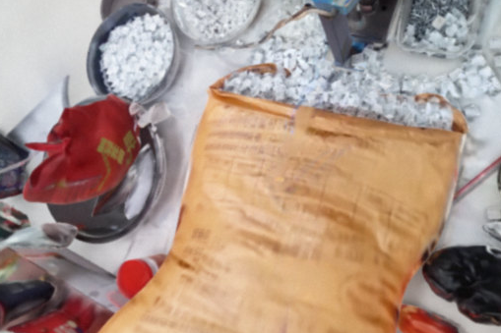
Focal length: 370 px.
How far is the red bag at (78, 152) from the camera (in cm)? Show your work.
Real size: about 23.7 cm
Opposite edges: (38, 165), (139, 134)
Size in the image = sqrt((139 - 38)^2 + (165 - 134)^2) = 106 px
Distance = focal length * real size / size in the image = 370 * 23.7 / 106 = 82.7 cm
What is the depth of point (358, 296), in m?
0.638
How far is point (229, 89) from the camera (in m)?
0.873
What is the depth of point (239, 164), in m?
0.772
